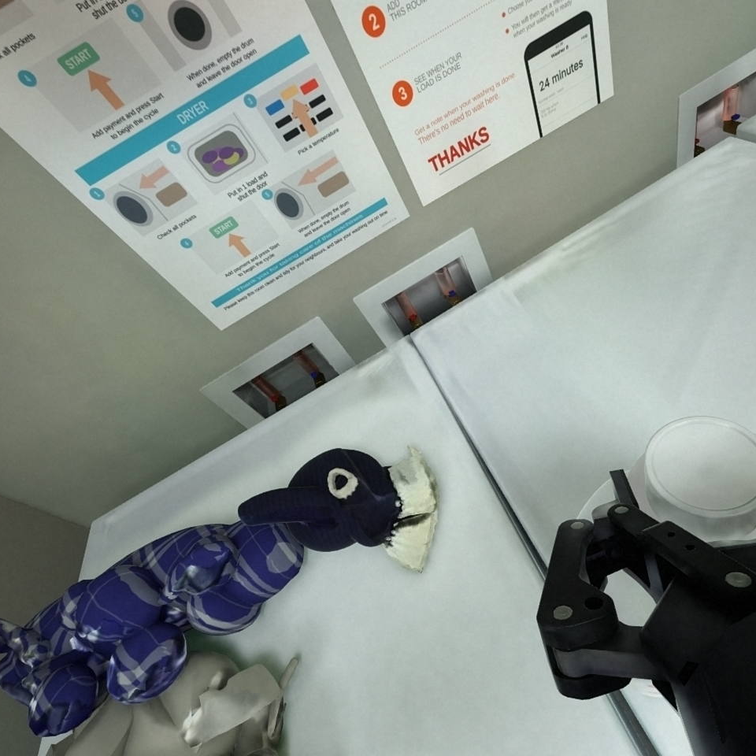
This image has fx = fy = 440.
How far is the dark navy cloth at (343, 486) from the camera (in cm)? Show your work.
Actual size ≈ 13.1 cm
Edges: (330, 551), (351, 449)
Apparent size = √((351 - 330)² + (551 - 449)²) = 104 px
Depth = focal length × actual size / apparent size = 440 × 13.1 / 104 = 55.4 cm
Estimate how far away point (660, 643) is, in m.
0.118
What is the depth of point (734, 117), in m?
0.977
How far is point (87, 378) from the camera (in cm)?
78.0
